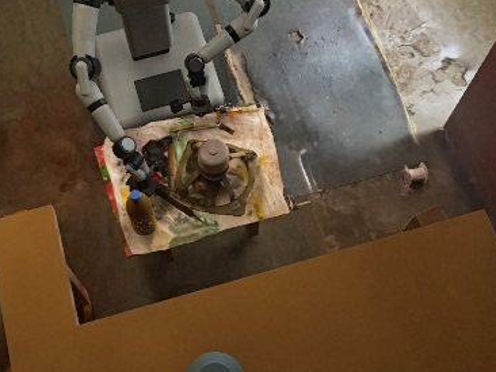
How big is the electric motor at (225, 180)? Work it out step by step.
Physical size ≈ 29.0 cm
Opposite edges: (177, 165), (252, 189)
Apparent size = √((252 - 177)² + (189 - 165)²) = 79 px
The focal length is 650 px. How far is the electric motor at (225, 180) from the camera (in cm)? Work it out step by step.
Depth = focal length × physical size / apparent size = 650 × 29.0 / 79 = 238.6 cm
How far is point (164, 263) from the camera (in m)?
2.57
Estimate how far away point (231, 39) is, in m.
2.18
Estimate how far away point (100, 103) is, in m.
2.09
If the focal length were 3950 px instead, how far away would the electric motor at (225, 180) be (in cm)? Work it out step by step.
Depth = focal length × physical size / apparent size = 3950 × 29.0 / 79 = 1450.0 cm
